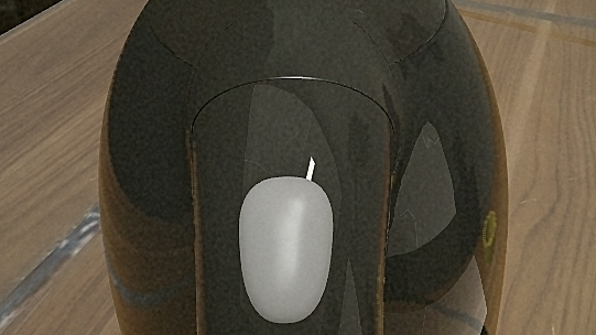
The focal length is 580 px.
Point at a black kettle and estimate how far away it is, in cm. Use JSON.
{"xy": [375, 195], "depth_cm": 11.3}
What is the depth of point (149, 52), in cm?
15.1
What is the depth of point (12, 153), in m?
0.447
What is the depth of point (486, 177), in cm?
16.6
